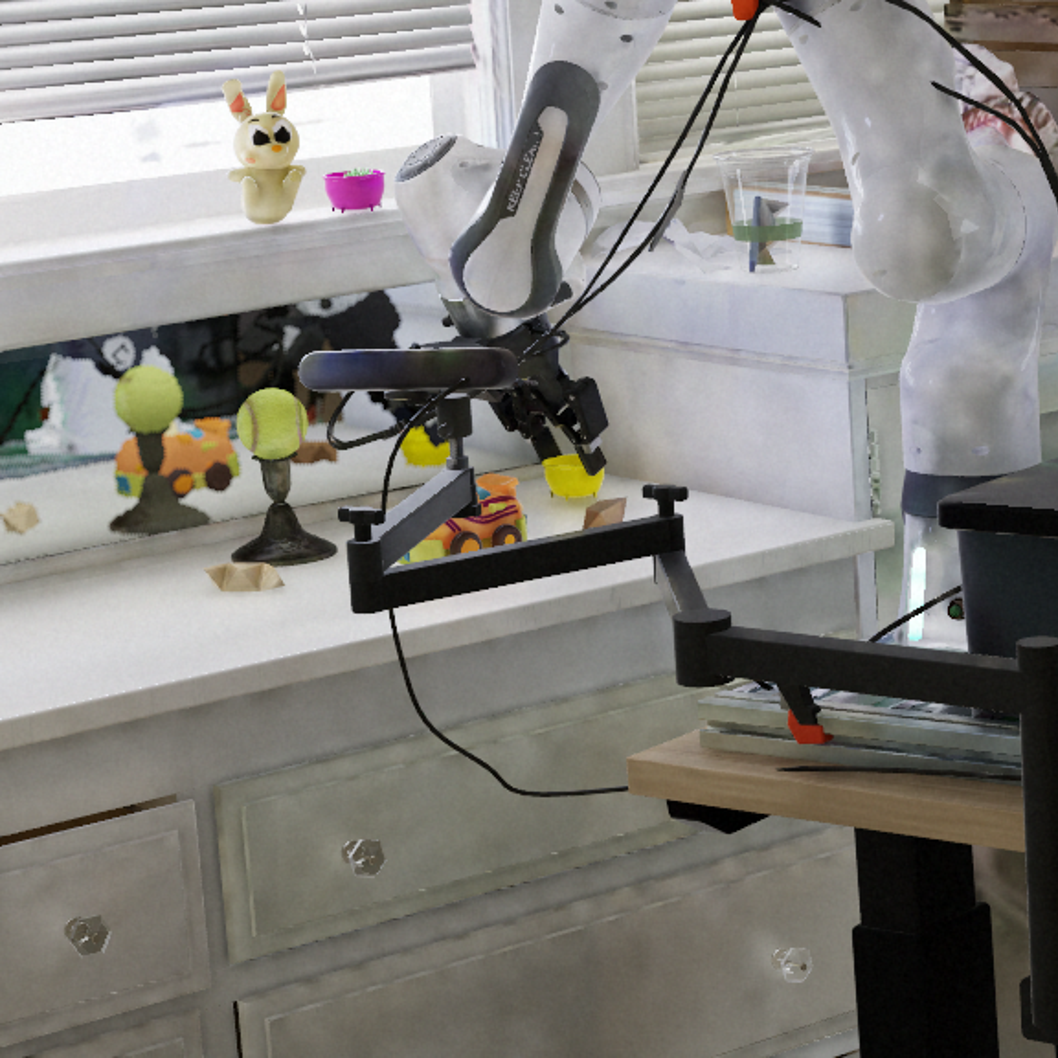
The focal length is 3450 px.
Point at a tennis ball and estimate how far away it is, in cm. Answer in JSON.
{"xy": [272, 428], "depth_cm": 303.9}
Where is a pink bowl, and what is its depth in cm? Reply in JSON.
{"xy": [364, 186], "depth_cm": 316.8}
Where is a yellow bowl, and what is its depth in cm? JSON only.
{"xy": [574, 474], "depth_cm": 323.8}
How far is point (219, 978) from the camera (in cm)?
273.7
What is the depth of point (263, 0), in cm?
314.1
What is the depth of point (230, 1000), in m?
2.746
